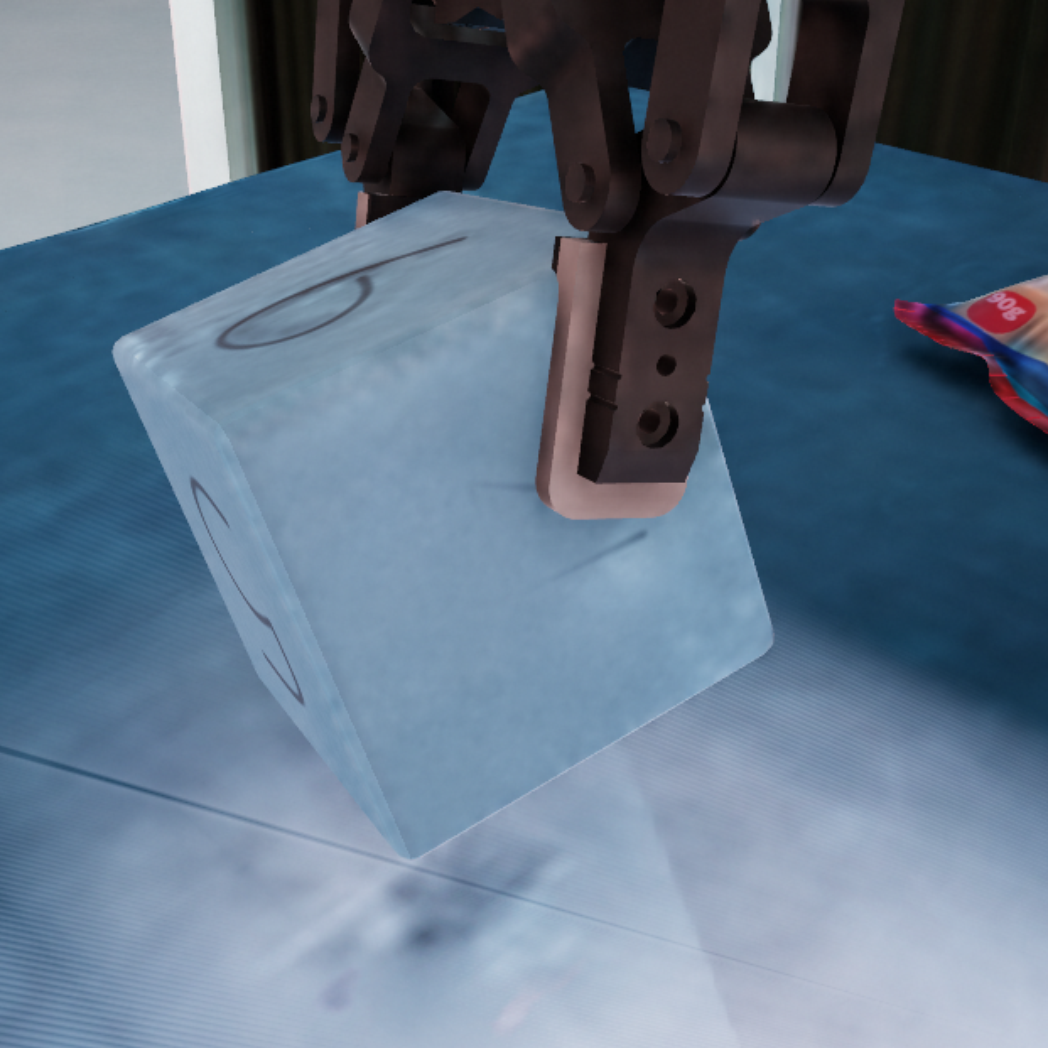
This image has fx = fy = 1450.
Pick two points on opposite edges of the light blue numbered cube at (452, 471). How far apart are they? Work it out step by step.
True size: about 9.3 cm
Edges: (343, 234), (585, 760)
Apparent size = sqrt((585 - 343)^2 + (760 - 234)^2) = 579 px
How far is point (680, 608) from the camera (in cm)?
21.2
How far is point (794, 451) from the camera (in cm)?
39.6
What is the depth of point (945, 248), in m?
0.519
